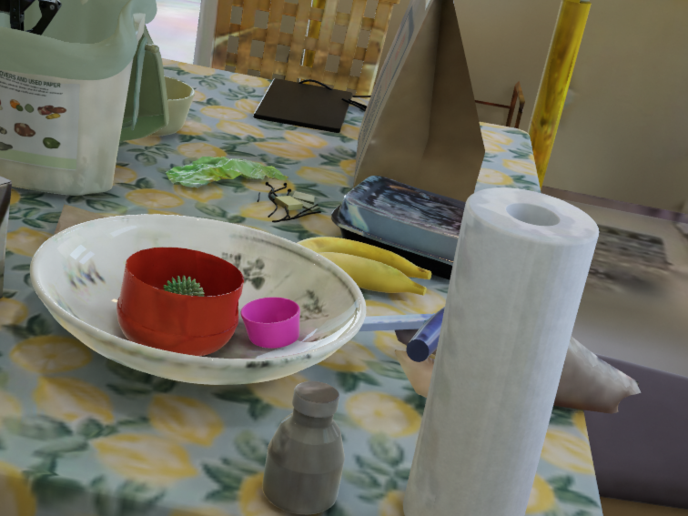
How far back is the spot at <240, 41> relative to the spot at <564, 227>, as seen by the camera? Use a full sentence. Along the optical axis, the spot at <240, 41> is offset behind the spot at <564, 227> by 167.4cm.
Which of these is closer to the viewer: the paper towel roll @ <508, 238> or the dark tablet @ <282, 104>? Use a full sentence. Of the paper towel roll @ <508, 238> and the dark tablet @ <282, 104>, the lower depth value goes to the paper towel roll.
How far does the spot at <21, 202> lie from the point of view of this shot? Use a full sentence. The spot at <21, 202> is at a depth of 143.1cm.
Give the depth of the small grey container @ <295, 466> relative to the camera. Use a full sentence. Along the camera's viewing axis, the small grey container @ <295, 466> is 91.7cm out.
Can you tell how far the spot at <310, 402> is from the camera? Use a full sentence. In this image, the depth of the spot at <310, 402> is roughly 90.8cm.
